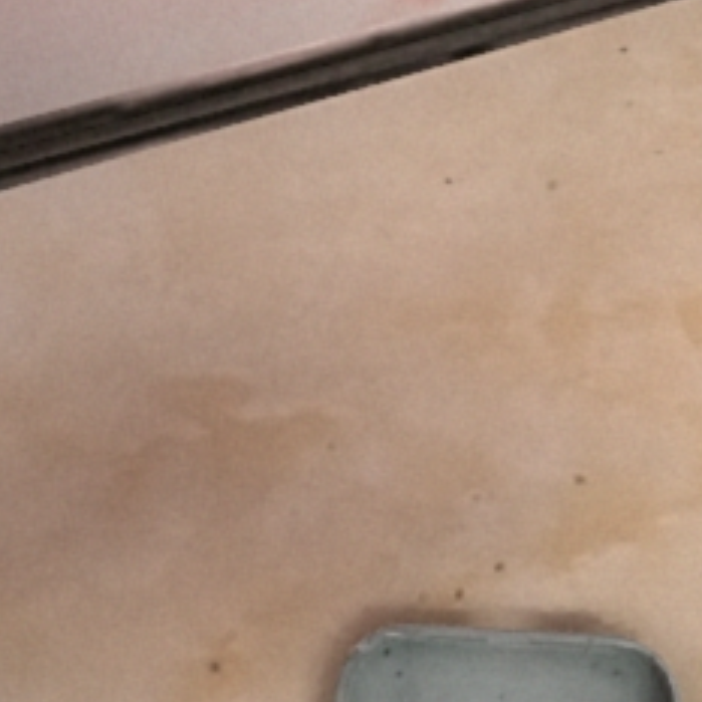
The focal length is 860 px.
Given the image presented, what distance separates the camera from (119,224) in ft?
0.880

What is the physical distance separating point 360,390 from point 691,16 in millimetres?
173

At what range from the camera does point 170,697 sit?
19.3 centimetres

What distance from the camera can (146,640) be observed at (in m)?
0.201

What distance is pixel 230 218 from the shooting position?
0.867 feet

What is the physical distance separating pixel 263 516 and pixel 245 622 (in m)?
0.026

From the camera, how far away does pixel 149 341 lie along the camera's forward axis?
0.245 m

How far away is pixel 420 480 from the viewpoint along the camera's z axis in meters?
0.212

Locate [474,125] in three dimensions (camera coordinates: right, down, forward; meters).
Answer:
(0.039, -0.068, 0.272)

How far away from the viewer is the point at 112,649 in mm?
201

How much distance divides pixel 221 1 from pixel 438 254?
0.123 m

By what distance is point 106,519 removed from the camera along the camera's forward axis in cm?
21.9

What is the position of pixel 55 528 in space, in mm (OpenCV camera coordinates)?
(-71, 45, 219)

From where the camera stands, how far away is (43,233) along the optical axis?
27.0cm

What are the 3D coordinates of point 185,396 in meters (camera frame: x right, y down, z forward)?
(-0.042, 0.013, 0.234)

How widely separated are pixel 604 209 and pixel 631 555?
10.6 cm
